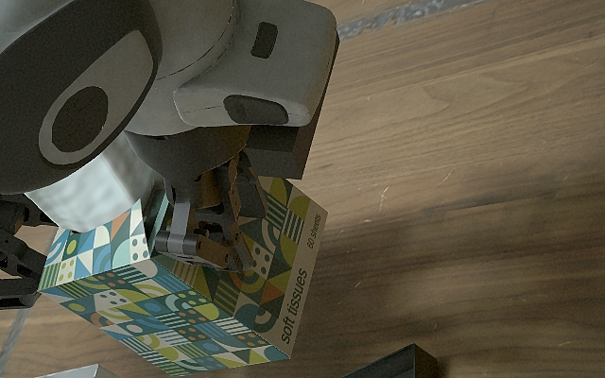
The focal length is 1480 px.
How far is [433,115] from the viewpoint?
1.059m

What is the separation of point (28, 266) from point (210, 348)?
13.5 centimetres

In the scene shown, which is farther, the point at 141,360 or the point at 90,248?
the point at 141,360

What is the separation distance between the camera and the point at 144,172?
90.7 centimetres

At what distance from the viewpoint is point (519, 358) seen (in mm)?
873

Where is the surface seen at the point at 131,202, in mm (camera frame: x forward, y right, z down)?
(901, -104, 8)

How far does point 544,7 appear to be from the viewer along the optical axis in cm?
103.4

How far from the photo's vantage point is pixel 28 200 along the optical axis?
1.002 meters

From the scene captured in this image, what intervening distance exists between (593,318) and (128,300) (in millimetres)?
288

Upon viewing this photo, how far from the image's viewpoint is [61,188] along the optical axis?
0.918 m

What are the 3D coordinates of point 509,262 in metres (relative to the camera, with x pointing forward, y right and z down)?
(0.923, 0.129, 0.046)

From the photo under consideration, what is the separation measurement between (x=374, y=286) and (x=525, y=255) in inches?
5.05

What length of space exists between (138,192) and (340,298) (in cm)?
19.1

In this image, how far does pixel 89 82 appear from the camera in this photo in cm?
63.6

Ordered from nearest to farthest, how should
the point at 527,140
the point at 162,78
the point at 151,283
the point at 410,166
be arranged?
the point at 162,78, the point at 151,283, the point at 527,140, the point at 410,166

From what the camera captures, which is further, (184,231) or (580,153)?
(580,153)

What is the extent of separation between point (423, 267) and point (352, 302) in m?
0.063

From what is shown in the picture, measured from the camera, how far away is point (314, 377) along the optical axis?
100.0 centimetres

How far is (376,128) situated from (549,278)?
0.251m

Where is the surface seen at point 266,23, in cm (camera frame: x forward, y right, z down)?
(74.1, -1.8, -8.3)

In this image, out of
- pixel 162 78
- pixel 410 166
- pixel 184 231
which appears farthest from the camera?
pixel 410 166

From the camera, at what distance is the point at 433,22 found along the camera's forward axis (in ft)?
3.679

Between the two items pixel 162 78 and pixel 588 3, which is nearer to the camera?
pixel 162 78
